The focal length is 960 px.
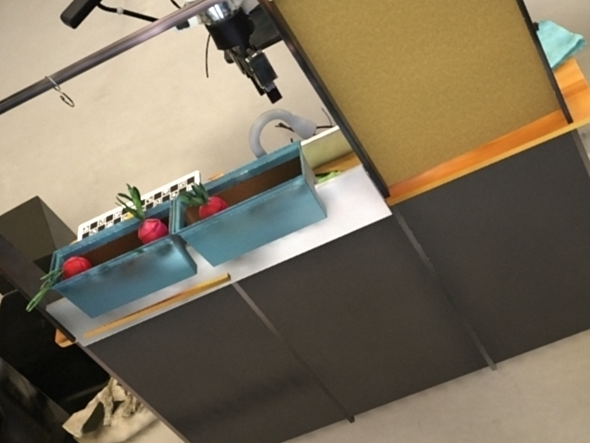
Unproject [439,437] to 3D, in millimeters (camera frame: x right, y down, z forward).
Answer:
(302, 454, 2044)

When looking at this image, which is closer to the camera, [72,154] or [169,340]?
[169,340]

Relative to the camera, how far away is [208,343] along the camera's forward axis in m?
1.947

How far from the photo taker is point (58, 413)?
256.2cm

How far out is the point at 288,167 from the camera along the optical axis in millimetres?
1701

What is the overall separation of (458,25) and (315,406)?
95.6cm

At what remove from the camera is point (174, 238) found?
67.40 inches

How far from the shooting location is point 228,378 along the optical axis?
2.029 metres

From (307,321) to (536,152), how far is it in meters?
0.564

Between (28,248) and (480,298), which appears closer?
(480,298)

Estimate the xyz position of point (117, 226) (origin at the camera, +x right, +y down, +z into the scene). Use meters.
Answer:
(-0.330, 0.009, 1.781)

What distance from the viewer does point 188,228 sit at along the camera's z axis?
1671 millimetres

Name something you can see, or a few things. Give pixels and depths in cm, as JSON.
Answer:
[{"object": "grey faucet", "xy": [298, 125], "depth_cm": 172.0}, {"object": "red radish toy", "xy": [147, 229], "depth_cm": 172.0}, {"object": "teal planter box", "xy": [265, 189], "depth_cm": 172.8}]

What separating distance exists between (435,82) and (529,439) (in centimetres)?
78.9

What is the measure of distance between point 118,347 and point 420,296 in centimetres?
61.0

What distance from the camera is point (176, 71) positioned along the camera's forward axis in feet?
11.671

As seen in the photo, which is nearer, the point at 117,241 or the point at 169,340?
the point at 117,241

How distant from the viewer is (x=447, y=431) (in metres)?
2.044
